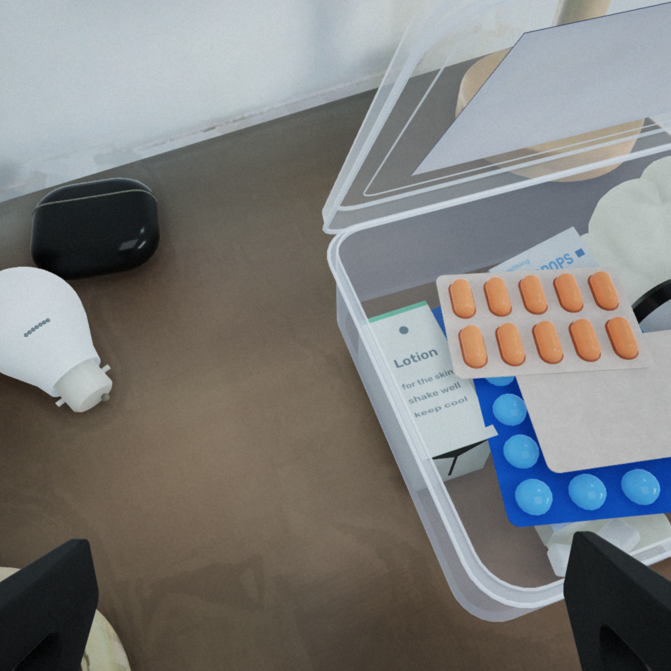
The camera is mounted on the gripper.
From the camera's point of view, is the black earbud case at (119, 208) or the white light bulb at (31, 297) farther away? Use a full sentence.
Seen from the camera, of the white light bulb at (31, 297) and the black earbud case at (119, 208) the further one is the black earbud case.
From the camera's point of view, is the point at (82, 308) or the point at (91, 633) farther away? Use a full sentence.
Seen from the camera, of the point at (91, 633) and the point at (82, 308) the further one is the point at (82, 308).
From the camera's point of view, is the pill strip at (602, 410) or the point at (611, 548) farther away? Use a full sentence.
Seen from the camera, of the point at (611, 548) and the pill strip at (602, 410) the further one is the pill strip at (602, 410).
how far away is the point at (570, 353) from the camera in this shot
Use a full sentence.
The camera is separated from the point at (570, 353) by 22.4 centimeters.
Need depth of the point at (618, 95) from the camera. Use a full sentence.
By my estimate, the point at (618, 95) is 20.3 centimeters from the camera.
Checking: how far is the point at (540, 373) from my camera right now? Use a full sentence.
The photo places the point at (540, 373) at a depth of 21.9 centimeters.
